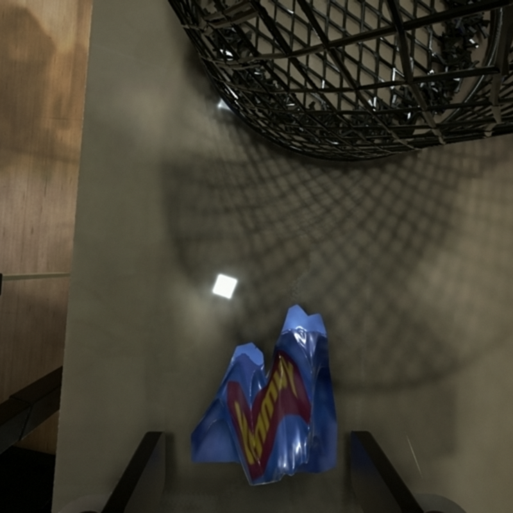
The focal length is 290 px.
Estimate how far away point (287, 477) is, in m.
0.12
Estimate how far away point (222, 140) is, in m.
0.12
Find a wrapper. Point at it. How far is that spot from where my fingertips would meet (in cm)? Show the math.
Where the fingertips would meet: at (257, 442), depth ≈ 11.8 cm
Wrapper: at (252, 435), depth ≈ 9.9 cm
Ahead = object depth - fingertip depth = 9.9 - 11.8 = -1.9 cm
Right of the fingertips ≈ -0.2 cm
Down from the fingertips ≈ -1.5 cm
Distance = sqrt(ahead^2 + right^2 + down^2) = sqrt((-1.9)^2 + (-0.2)^2 + (-1.5)^2) = 2.4 cm
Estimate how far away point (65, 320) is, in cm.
103.0
